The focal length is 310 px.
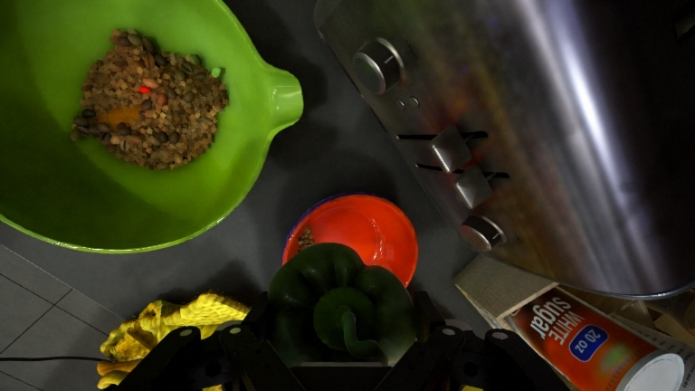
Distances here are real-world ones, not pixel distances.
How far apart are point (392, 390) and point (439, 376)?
0.87 inches

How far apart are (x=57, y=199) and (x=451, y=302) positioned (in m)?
0.430

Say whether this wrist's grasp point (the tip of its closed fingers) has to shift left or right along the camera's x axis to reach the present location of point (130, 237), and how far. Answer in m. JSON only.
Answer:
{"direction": "left", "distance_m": 0.156}

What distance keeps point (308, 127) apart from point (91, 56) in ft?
0.584

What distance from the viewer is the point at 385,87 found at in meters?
0.205

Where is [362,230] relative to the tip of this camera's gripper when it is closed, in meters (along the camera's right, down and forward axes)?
(0.019, -0.023, 0.160)

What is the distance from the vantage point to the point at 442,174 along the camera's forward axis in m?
0.265

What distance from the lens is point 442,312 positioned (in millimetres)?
423

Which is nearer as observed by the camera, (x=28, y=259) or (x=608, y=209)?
(x=608, y=209)

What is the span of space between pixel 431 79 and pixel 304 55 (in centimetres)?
15.1

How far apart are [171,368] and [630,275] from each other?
0.864ft

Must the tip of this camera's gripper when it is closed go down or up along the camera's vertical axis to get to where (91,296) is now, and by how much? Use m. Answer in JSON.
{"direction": "down", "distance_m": 0.034}

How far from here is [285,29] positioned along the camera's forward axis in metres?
0.281

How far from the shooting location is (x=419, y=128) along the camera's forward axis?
9.42 inches

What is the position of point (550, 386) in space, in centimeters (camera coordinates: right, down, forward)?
(6.3, 5.9, 9.5)

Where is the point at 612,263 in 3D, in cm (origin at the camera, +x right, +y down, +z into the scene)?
(17.3, 4.5, 20.0)

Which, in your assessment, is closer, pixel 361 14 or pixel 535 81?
pixel 535 81

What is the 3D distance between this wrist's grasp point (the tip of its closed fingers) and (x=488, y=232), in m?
0.143

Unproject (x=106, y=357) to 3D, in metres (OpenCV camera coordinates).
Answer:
(-0.910, 0.613, 1.159)

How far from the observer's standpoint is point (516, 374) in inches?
4.16

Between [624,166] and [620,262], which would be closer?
[624,166]

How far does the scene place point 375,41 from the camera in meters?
0.198

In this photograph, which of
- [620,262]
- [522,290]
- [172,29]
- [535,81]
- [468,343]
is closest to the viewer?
[468,343]

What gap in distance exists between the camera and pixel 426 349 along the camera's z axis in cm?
10.7

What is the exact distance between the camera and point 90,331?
1.120m

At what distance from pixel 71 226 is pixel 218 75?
153 mm

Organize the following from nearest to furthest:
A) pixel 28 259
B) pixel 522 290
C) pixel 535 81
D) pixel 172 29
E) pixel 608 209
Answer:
1. pixel 535 81
2. pixel 608 209
3. pixel 172 29
4. pixel 28 259
5. pixel 522 290
